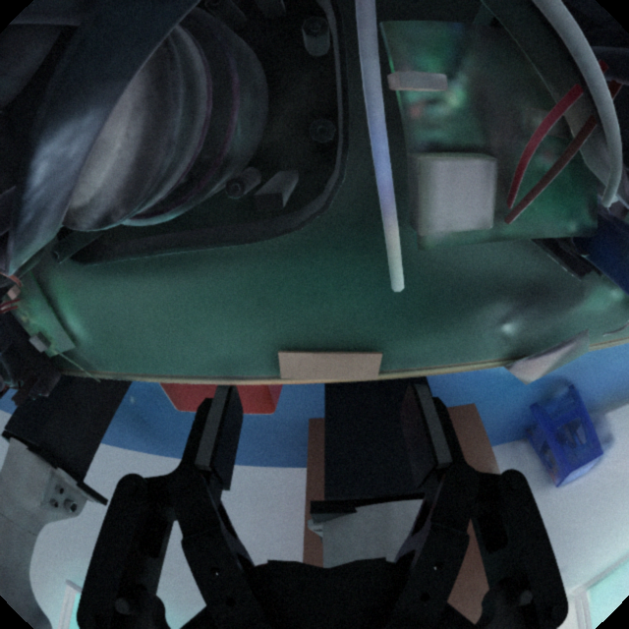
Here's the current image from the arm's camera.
1. Is the distance from the camera to the stool at pixel [580, 462] greater than the distance to the small flat board at pixel [321, 365]? Answer yes or no.
Yes.
2. how far past point [120, 67] is point [237, 216], depth-wise
Tell me briefly.
It's 0.070 meters deeper.
3. Estimate, in the real 3D scene, the distance from the small flat board at pixel [321, 365] to point [392, 483]. Tell me briefly.
Looks like 0.212 meters.
4. Depth reading at point [392, 483]? Tell me briefly.
The depth is 0.257 meters.
5. Compute the depth of point [339, 456] in camera coordinates. Tell me briefly.
0.291 meters.
6. depth of point [399, 254]
Tell me briefly.
It's 0.035 meters away.
7. How far is point [249, 208] from me, looking through this camera? Tell me briefly.
Depth: 0.091 meters.
